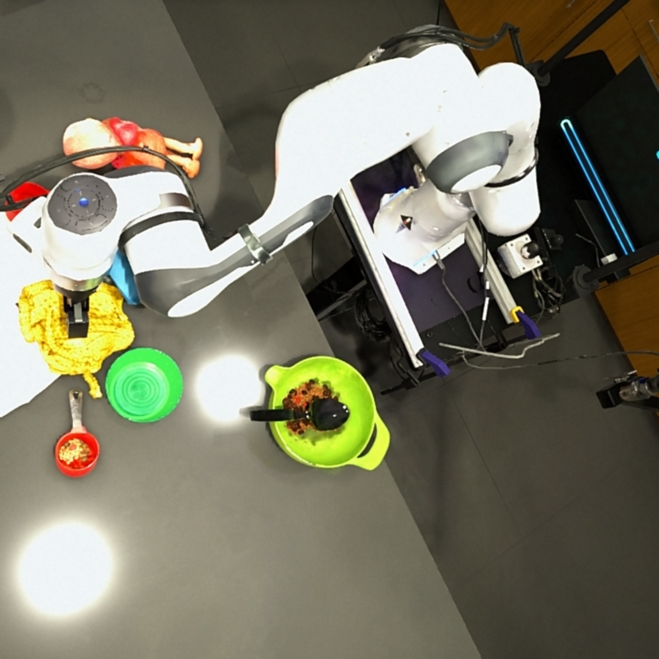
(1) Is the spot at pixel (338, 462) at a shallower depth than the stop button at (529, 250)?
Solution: Yep.
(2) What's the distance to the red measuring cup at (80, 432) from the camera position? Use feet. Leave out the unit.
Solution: 3.4
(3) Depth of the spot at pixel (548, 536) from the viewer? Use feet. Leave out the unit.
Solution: 8.1
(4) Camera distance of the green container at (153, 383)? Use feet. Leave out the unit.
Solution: 3.7
